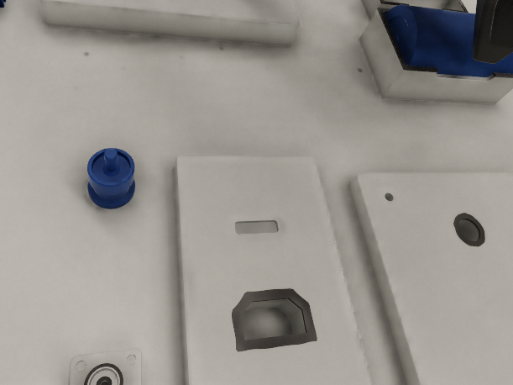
- How far is the small blue stepped cylinder at <105, 164> from where the picture was taken?
A: 58.1 cm B: 21.4 cm C: 35.3 cm D: 13.0 cm
- D
- For my lab report, what is the width of the small blue stepped cylinder at <105, 164>?
A: 1.3 cm B: 2.8 cm
- A
